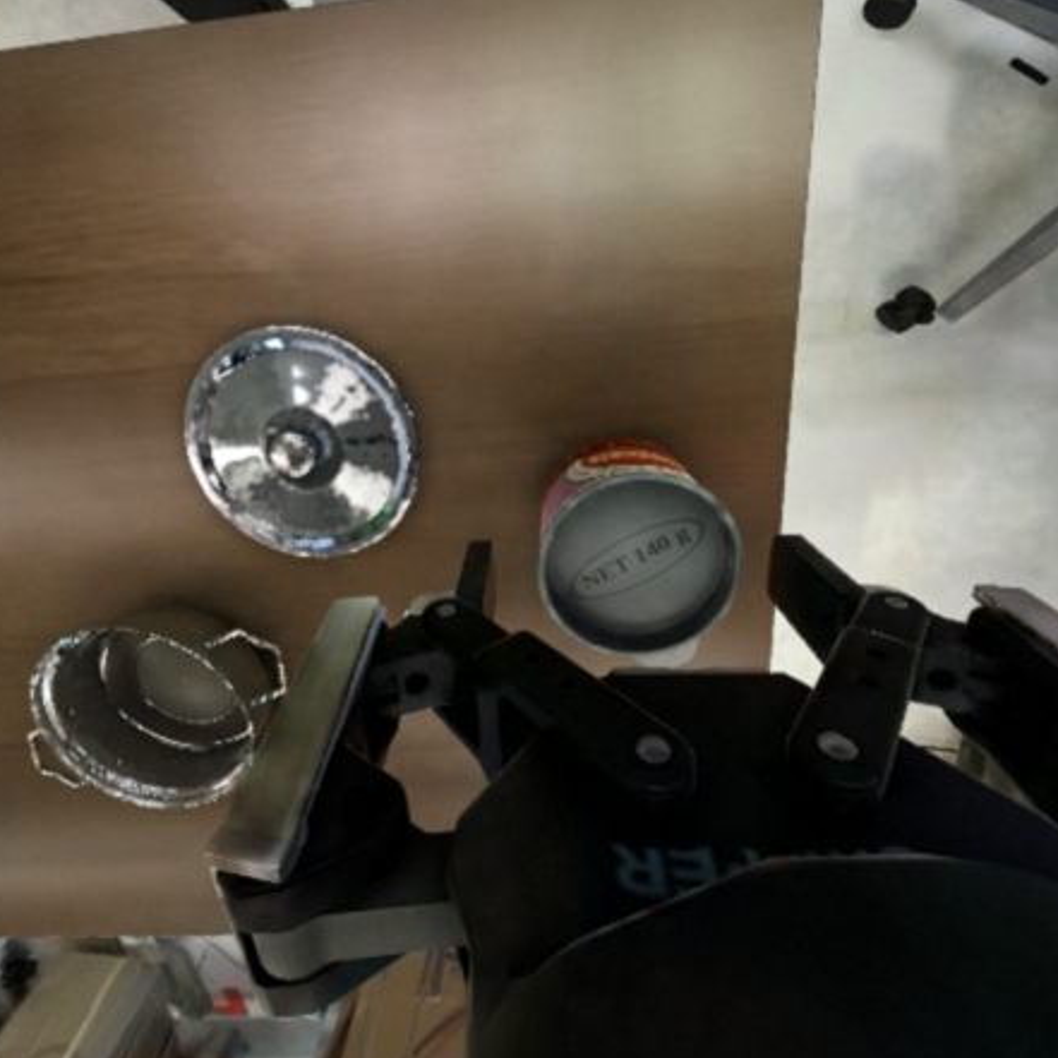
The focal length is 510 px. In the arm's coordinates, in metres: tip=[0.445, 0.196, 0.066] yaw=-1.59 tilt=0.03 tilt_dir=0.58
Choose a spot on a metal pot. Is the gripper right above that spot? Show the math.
Metal pot: pixel (188, 718)
Spot straight below the gripper: (608, 500)
Gap right in the picture ≈ -0.211 m
Gap up in the picture ≈ -0.115 m
Picture right, in the arm's axes = (cos(yaw), sin(yaw)) = (cos(-1.59), sin(-1.59)) = (-0.019, -1.000)
Picture up, in the arm's axes = (-sin(yaw), cos(yaw)) = (1.000, -0.019)
Move = gap right × picture right + gap up × picture up = -0.211 × (-0.019, -1.000) + (-0.115) × (1.000, -0.019) = (-0.111, 0.213) m
New position = tip + move = (0.445, 0.196) + (-0.111, 0.213) = (0.334, 0.409) m
Distance to move = √((-0.111)² + 0.213²) = 0.240 m
Lined up (within 0.02 m)? 0.240 ≥ 0.02, so no
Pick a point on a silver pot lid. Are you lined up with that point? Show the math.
Silver pot lid: pixel (329, 478)
Spot straight below the gripper: (608, 500)
Gap right in the picture ≈ -0.116 m
Gap up in the picture ≈ 0.012 m
Picture right, in the arm's axes = (cos(yaw), sin(yaw)) = (cos(-1.59), sin(-1.59)) = (-0.019, -1.000)
Picture up, in the arm's axes = (-sin(yaw), cos(yaw)) = (1.000, -0.019)
Move = gap right × picture right + gap up × picture up = -0.116 × (-0.019, -1.000) + 0.012 × (1.000, -0.019) = (0.014, 0.116) m
New position = tip + move = (0.445, 0.196) + (0.014, 0.116) = (0.459, 0.312) m
Distance to move = √(0.014² + 0.116²) = 0.117 m
Lined up (within 0.02 m)? 0.117 ≥ 0.02, so no
